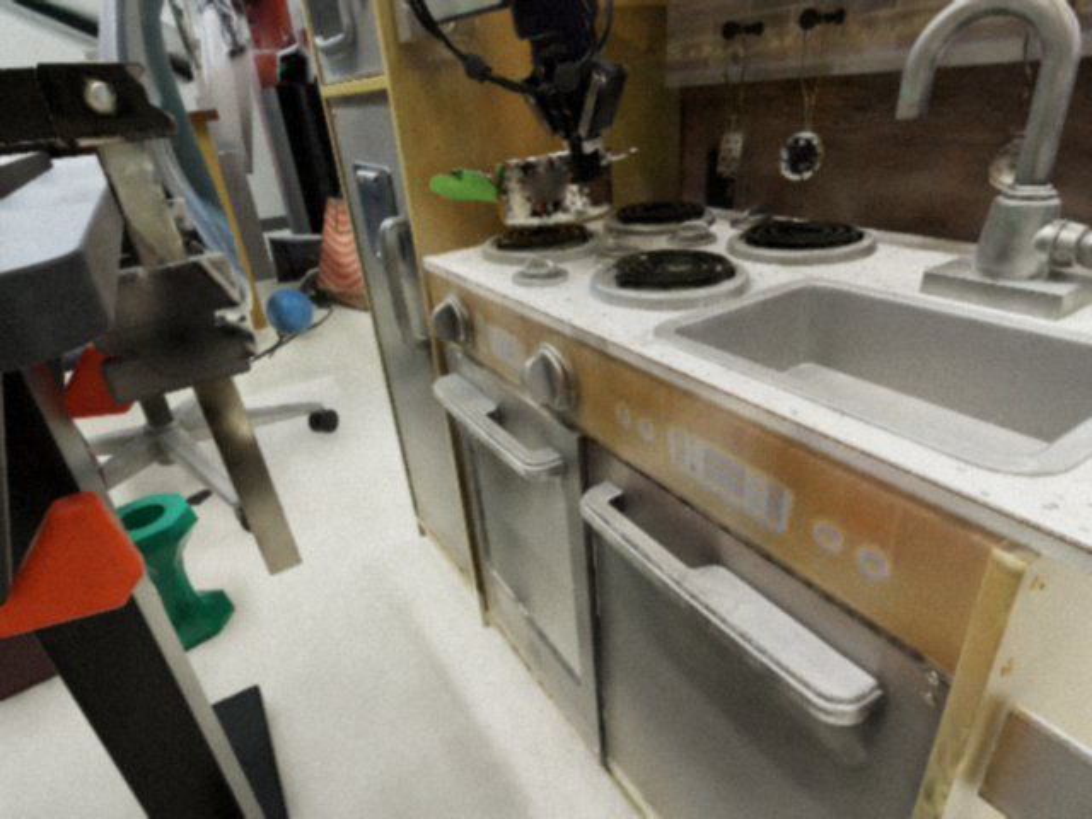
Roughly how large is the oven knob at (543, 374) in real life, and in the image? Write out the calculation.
Actual size: about 4.4 cm
Edge pixels: (543, 350), (543, 404)
Size in the image = 404 - 350 = 54 px
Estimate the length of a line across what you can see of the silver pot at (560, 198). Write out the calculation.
Actual size: about 6.2 cm
Edge pixels: (555, 153), (566, 221)
Size in the image = sqrt((566 - 555)^2 + (221 - 153)^2) = 69 px
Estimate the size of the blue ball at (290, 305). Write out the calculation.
Actual size: about 15.7 cm
Edge pixels: (290, 288), (290, 333)
Size in the image = 333 - 288 = 45 px
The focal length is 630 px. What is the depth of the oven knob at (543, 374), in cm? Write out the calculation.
Depth = focal length * actual size / size in the image = 630 * 4.4 / 54 = 51.3 cm
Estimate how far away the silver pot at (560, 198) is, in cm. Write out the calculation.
Depth = focal length * actual size / size in the image = 630 * 6.2 / 69 = 56.6 cm
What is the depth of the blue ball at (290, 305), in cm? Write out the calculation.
Depth = focal length * actual size / size in the image = 630 * 15.7 / 45 = 219.8 cm
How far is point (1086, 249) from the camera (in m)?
0.395
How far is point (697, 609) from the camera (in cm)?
39.5
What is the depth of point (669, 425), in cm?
42.2
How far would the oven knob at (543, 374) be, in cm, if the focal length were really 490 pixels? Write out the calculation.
Depth = focal length * actual size / size in the image = 490 * 4.4 / 54 = 39.9 cm
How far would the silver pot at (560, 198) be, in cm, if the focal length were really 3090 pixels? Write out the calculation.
Depth = focal length * actual size / size in the image = 3090 * 6.2 / 69 = 277.7 cm
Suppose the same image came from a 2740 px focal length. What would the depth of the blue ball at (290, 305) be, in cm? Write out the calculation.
Depth = focal length * actual size / size in the image = 2740 * 15.7 / 45 = 956.0 cm
